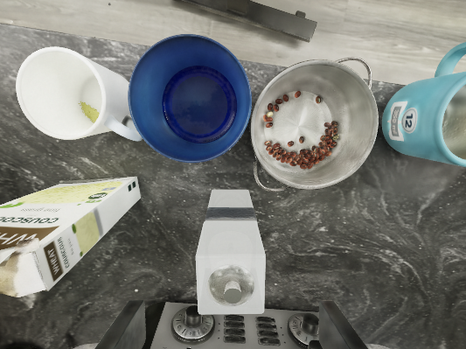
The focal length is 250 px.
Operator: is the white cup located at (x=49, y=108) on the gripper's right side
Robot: no
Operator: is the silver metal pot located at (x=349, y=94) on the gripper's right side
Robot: yes
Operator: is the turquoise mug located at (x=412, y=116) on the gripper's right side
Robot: yes
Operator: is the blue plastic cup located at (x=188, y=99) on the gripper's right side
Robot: no
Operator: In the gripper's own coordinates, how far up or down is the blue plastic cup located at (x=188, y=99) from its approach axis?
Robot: up by 13.3 cm
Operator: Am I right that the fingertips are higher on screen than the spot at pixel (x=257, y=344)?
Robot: yes
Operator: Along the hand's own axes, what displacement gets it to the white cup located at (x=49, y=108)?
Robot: left by 16.9 cm / up by 12.7 cm / forward by 10.1 cm
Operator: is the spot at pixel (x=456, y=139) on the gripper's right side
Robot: yes
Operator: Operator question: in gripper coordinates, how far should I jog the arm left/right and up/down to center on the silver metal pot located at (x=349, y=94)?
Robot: right by 12.3 cm / up by 14.7 cm
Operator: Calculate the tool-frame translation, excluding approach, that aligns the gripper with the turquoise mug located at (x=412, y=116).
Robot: right by 17.0 cm / up by 11.9 cm
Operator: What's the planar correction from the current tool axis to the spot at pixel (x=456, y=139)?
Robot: right by 23.8 cm / up by 10.0 cm
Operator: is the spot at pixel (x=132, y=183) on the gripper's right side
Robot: no
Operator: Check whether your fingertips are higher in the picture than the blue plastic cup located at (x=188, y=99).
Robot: no
